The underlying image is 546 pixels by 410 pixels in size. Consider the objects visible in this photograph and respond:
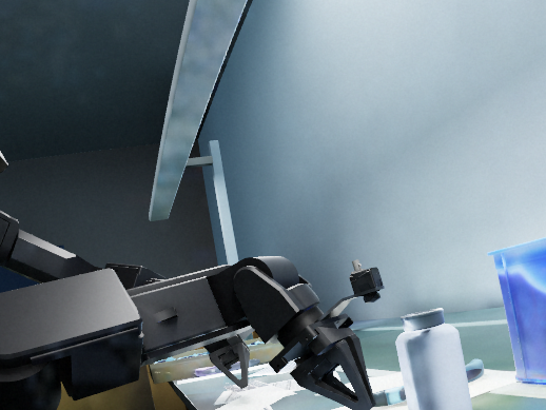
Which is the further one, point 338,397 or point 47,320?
point 338,397

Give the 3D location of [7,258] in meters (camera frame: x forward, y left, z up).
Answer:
(1.029, 0.548, -0.108)

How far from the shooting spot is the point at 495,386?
24.75 inches

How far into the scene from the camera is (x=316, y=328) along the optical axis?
1.719ft

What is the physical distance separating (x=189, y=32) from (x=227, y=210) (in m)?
1.118

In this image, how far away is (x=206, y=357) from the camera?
5.217 feet

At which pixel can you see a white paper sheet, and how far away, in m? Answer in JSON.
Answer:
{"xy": [254, 401], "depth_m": 0.935}

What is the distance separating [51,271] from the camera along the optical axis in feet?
3.554

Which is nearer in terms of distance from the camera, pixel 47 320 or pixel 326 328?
pixel 47 320

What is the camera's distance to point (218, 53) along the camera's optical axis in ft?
3.791

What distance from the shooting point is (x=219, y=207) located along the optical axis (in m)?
2.097

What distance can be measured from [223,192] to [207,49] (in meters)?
1.028

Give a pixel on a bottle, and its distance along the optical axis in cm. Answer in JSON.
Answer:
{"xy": [435, 366], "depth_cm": 54.2}

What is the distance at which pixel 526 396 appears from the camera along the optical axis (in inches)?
21.79

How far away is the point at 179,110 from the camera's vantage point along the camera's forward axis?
1433mm

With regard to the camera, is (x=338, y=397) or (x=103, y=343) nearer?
(x=103, y=343)

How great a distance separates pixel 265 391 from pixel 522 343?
0.569 meters

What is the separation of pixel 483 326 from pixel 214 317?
40.18 inches

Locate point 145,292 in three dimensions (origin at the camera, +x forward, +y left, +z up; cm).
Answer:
(55.5, 13.4, -9.1)
